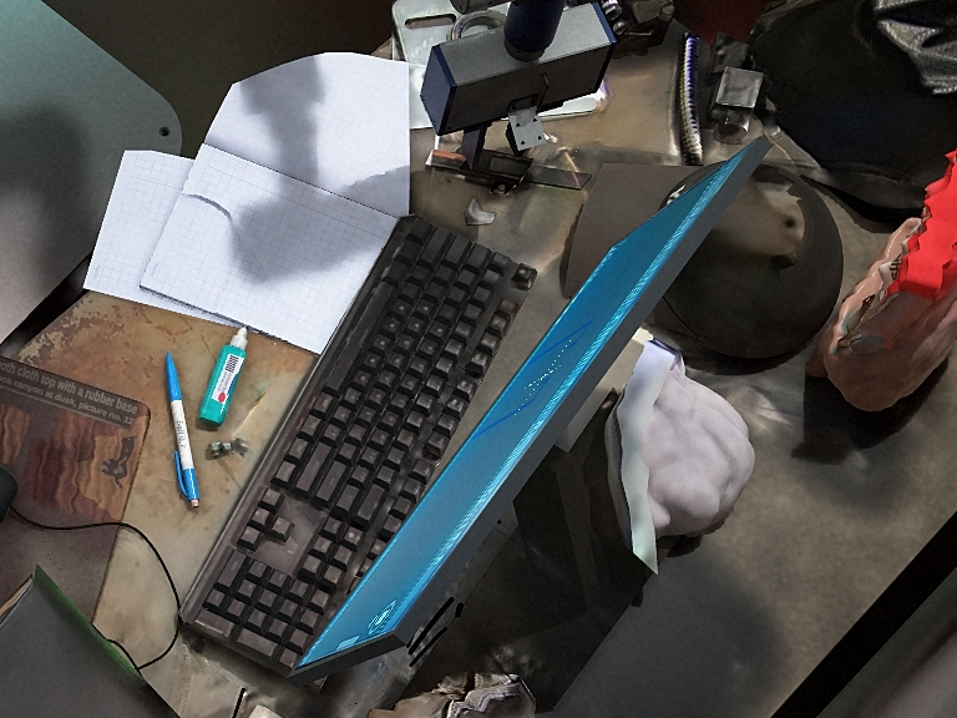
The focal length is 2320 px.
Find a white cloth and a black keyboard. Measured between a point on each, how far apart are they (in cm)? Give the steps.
White cloth: pixel (685, 433), depth ≈ 200.1 cm
Black keyboard: pixel (440, 340), depth ≈ 205.9 cm
Gap in the image plane ≈ 22.4 cm
Depth gap = 205.9 − 200.1 = 5.8 cm
Straight-line distance = √(gap in the image plane² + depth gap²) = √(22.4² + 5.8²) = 23.1 cm
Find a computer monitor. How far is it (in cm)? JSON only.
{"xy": [553, 557], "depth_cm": 195.4}
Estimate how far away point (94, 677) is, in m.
1.878
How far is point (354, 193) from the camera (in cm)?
212.9
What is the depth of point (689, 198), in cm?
183.4
